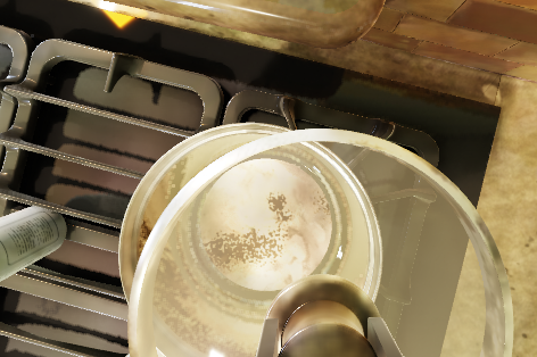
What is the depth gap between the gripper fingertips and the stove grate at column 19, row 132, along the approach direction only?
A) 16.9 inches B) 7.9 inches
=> B
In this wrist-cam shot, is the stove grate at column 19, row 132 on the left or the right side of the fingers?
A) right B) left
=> B
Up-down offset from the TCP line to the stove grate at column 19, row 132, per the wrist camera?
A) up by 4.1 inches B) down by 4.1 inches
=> A
